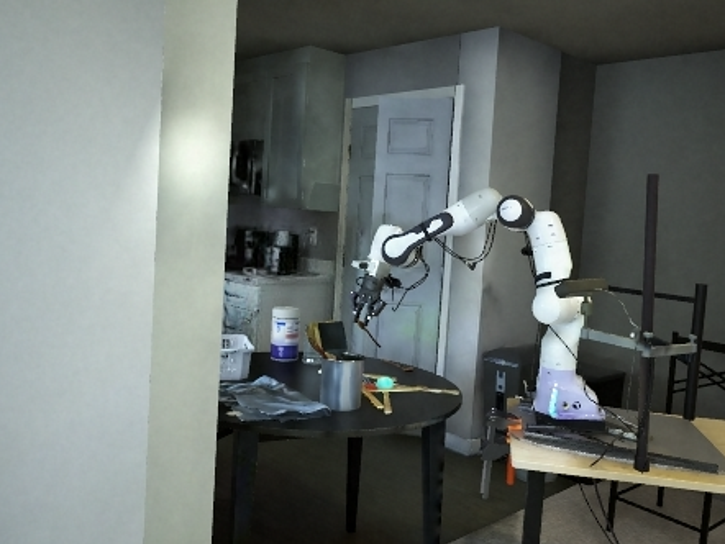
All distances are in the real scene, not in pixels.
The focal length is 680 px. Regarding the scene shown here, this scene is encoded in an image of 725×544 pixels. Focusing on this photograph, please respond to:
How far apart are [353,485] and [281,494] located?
54.8 cm

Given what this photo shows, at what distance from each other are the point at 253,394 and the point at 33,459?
41.09 inches

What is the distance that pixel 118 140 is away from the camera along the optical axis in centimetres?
115.9

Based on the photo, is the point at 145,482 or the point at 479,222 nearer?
the point at 145,482

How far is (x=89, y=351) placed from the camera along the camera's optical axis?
1.17 metres

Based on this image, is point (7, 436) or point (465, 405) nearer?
point (7, 436)

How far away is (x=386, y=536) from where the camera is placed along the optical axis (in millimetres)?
2913

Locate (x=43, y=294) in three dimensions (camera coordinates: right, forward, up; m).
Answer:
(-0.512, 1.105, -0.035)

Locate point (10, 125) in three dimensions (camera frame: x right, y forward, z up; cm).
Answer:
(-53.6, 104.6, 22.4)

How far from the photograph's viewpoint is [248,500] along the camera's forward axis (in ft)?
6.53

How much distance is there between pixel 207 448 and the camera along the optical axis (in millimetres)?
1342

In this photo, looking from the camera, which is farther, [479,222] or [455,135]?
[455,135]

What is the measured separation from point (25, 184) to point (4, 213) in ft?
0.18

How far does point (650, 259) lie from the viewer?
1.76m

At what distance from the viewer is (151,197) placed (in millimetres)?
1210

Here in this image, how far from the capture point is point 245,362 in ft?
7.91

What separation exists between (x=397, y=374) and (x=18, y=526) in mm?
1657
